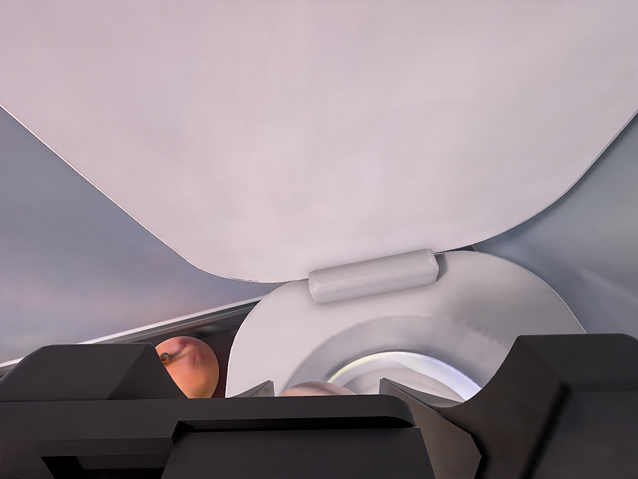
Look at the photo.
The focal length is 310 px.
* **the point at <217, 113> depth (from camera):** 4.9 in
* **the point at <149, 42> depth (from camera):** 3.9 in
* **the point at <379, 284> depth (from camera):** 9.7 in
